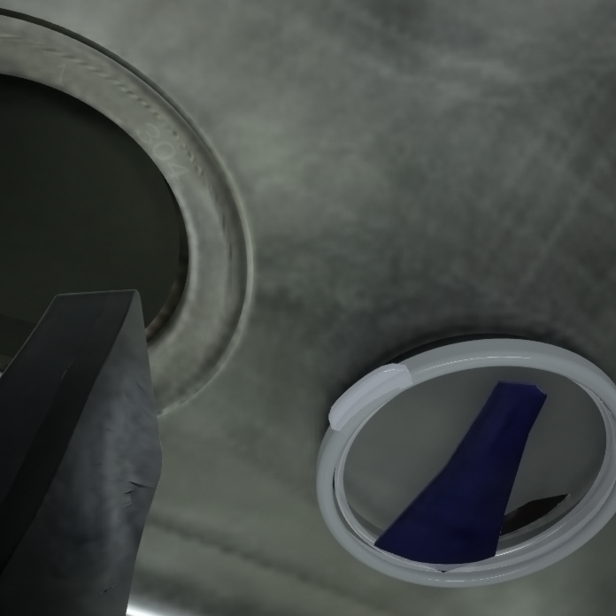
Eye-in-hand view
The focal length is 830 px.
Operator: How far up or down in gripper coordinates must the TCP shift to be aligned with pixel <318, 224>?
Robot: 2.9cm down
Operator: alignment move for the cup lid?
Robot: 2.3cm right, then 9.9cm down
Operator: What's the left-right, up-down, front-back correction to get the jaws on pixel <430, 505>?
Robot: 1.9cm right, then 11.6cm down, then 11.6cm forward
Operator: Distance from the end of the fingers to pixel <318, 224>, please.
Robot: 11.9cm
